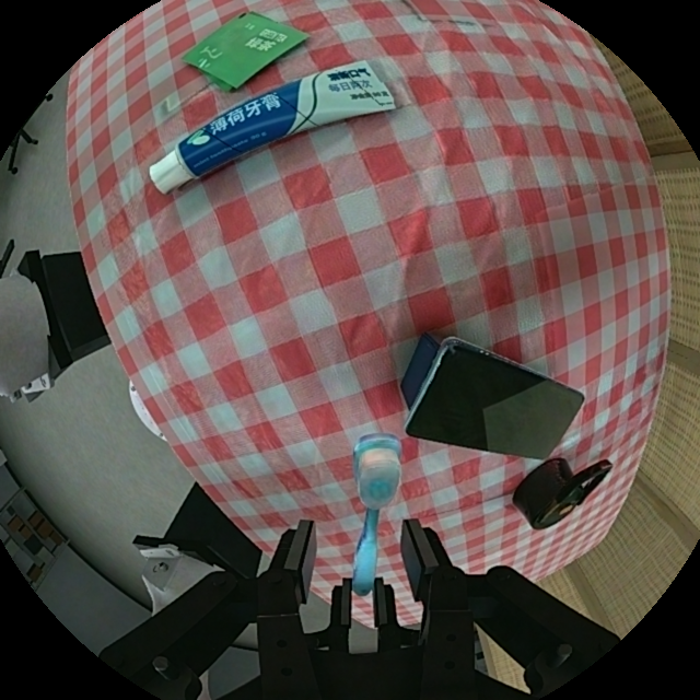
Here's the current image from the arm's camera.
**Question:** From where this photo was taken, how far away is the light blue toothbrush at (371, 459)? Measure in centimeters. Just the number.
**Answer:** 7.6

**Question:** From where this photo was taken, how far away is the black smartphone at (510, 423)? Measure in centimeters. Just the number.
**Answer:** 18.2

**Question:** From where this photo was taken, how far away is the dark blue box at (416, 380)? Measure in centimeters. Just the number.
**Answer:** 19.5

